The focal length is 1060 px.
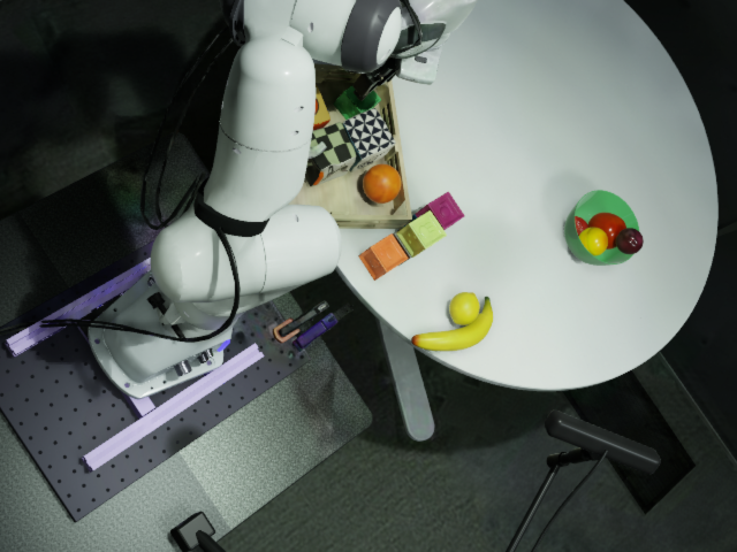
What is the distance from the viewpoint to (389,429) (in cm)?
265.1

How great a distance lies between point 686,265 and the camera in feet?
7.282

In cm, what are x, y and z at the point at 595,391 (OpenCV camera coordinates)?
(62.8, 32.0, 294.1)

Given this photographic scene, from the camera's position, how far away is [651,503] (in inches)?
114.44

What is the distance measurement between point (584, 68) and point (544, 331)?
610mm

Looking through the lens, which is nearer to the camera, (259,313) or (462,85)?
(259,313)

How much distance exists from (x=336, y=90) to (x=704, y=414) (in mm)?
1647

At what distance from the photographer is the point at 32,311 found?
1603 millimetres

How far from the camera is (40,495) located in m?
1.543

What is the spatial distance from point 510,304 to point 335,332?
74.8cm

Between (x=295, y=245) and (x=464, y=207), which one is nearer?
(x=295, y=245)

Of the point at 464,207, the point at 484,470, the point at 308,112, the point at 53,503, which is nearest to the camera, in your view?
the point at 308,112

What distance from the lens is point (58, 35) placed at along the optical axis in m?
2.590

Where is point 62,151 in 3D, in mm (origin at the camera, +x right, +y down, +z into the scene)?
(-724, -296, 2509)

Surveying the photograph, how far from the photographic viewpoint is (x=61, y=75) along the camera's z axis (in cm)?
256.3

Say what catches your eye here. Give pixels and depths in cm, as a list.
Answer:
- orange fruit (388,182): 189.1 cm
- yellow lemon (469,307): 191.1 cm
- yellow banana (469,339): 191.3 cm
- lime green block (426,227): 186.1 cm
- orange block (377,255): 186.1 cm

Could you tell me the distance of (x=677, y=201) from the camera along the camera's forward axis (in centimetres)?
226.0

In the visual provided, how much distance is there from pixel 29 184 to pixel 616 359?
1376 millimetres
